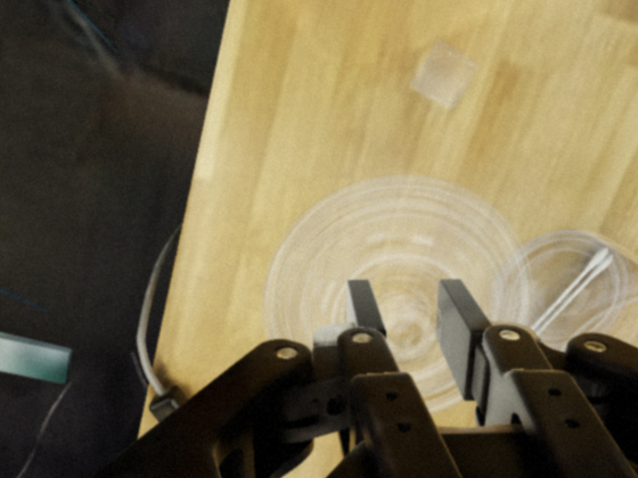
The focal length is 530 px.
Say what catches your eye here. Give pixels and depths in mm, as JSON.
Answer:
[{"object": "thin grey strand", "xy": [166, 250], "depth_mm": 389}]

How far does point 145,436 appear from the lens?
0.094 meters

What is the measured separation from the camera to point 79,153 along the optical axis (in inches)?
39.82

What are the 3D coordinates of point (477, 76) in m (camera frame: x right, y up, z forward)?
(0.083, 0.085, 0.276)

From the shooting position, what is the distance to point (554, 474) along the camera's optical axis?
8.0cm

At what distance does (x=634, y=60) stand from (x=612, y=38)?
0.68 inches

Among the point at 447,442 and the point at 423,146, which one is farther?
the point at 423,146

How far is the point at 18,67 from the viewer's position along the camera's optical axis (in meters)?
0.961

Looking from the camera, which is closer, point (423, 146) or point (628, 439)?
point (628, 439)

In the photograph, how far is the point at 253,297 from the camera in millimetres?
320

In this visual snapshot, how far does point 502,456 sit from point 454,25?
0.764 feet

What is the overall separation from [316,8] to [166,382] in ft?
0.792

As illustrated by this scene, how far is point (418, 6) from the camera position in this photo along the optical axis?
0.870ft

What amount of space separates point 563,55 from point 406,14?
85mm

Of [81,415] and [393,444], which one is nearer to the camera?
[393,444]

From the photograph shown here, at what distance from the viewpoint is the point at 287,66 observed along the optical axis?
275 millimetres

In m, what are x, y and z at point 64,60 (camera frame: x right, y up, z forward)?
(-0.454, 0.318, 0.956)

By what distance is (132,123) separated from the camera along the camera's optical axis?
992mm
